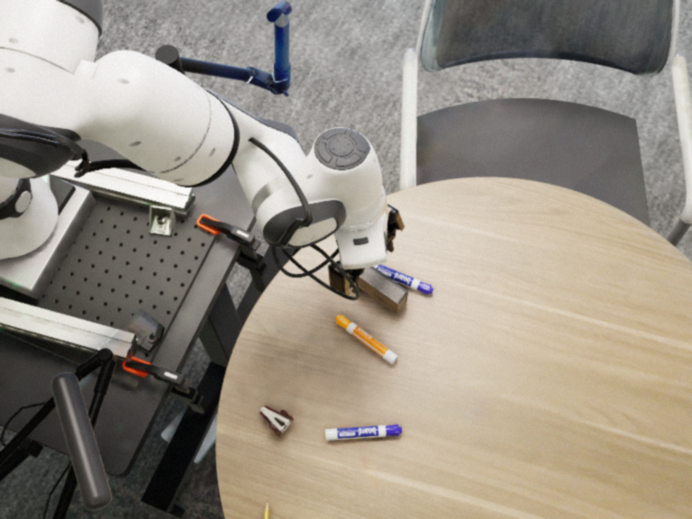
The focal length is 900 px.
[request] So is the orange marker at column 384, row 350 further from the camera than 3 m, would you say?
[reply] No.
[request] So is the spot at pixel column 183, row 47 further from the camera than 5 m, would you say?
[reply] No.
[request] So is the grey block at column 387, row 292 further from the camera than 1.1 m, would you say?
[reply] Yes.
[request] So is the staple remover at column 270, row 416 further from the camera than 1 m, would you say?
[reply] Yes.
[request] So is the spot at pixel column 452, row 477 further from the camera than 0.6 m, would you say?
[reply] Yes.
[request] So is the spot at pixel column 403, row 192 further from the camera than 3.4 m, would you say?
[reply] No.
